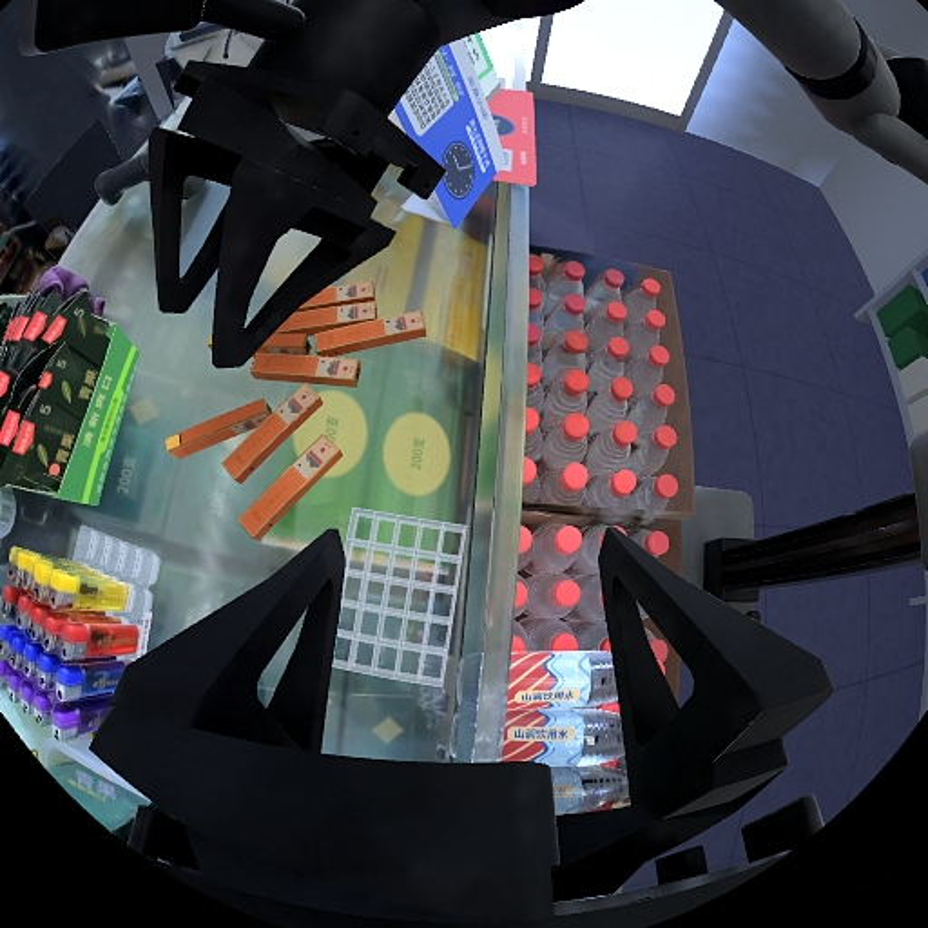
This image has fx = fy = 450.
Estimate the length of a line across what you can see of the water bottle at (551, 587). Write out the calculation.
True span: about 5.9 cm
Edge pixels: (551, 571), (551, 618)
Span in the image = 618 - 571 = 47 px
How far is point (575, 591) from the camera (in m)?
0.49
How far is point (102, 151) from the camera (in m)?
0.91
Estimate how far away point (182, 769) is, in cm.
4.4
